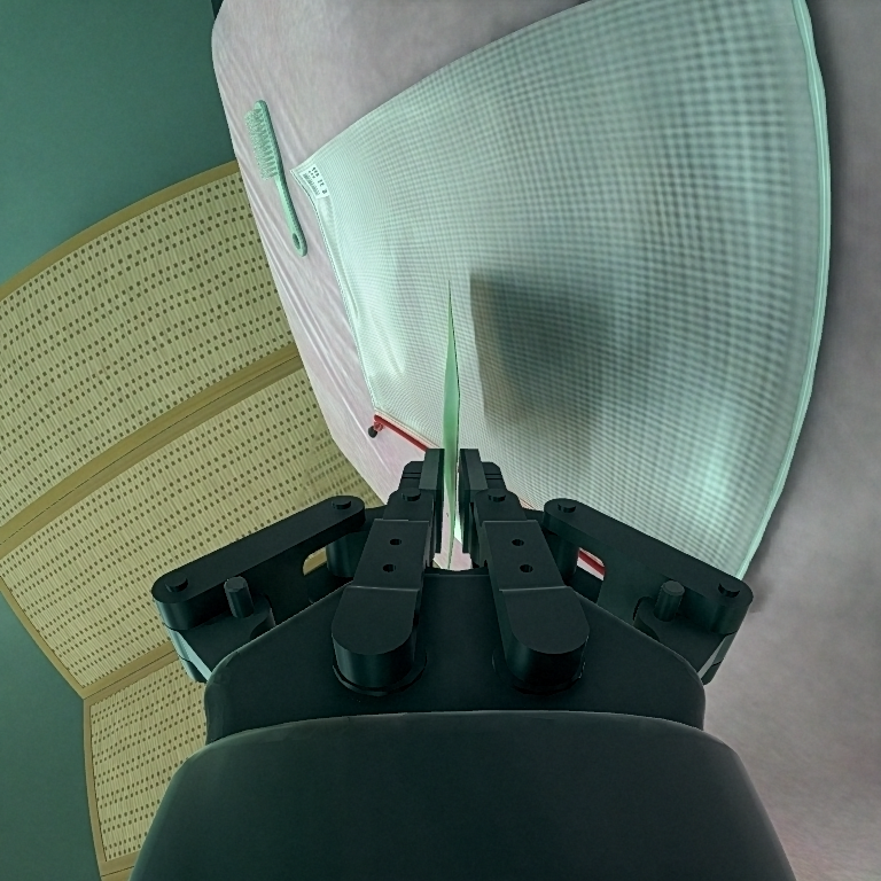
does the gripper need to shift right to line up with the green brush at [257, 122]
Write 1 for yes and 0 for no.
0
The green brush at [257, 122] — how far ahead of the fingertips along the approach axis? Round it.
Approx. 22 cm.
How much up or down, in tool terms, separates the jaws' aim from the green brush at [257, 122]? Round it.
24 cm up.
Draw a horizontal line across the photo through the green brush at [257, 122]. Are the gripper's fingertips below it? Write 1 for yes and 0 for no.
1.
